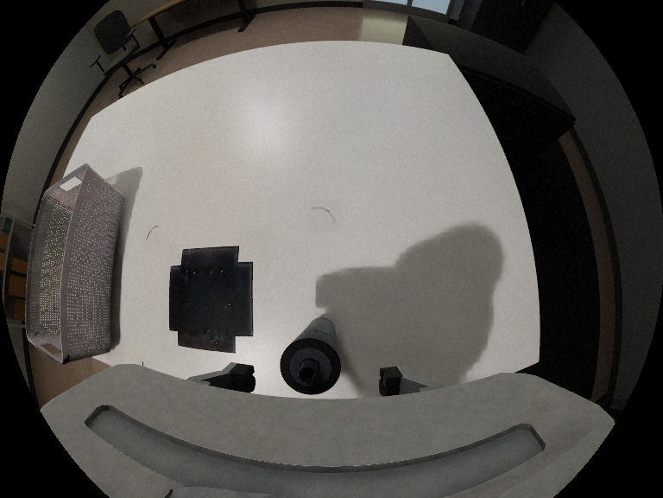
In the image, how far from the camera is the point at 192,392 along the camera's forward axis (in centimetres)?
6.6

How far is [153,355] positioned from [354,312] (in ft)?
1.099

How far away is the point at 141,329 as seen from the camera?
277mm

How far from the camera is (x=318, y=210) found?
0.321m

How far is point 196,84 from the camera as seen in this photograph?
413 mm

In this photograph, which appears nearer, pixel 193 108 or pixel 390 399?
pixel 390 399

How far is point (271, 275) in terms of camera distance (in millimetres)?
300

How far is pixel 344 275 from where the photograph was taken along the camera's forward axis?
11.77 inches

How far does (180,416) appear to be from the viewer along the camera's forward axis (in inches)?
1.98

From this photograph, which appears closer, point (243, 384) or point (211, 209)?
point (243, 384)

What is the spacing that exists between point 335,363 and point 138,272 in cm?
38.7

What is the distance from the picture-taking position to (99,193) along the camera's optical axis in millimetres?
260

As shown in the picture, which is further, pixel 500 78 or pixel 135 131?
pixel 500 78

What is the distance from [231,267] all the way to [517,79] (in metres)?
1.175

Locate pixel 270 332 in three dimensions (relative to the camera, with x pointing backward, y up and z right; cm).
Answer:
(-28.2, -11.0, -8.0)

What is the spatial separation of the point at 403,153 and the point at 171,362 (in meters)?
0.504

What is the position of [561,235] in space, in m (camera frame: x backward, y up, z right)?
(-1.092, 0.100, 1.711)

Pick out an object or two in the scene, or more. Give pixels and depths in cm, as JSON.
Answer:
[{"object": "black cylinder", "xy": [318, 357], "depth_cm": 11.5}, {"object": "grey container", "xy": [88, 226], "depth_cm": 23.7}]
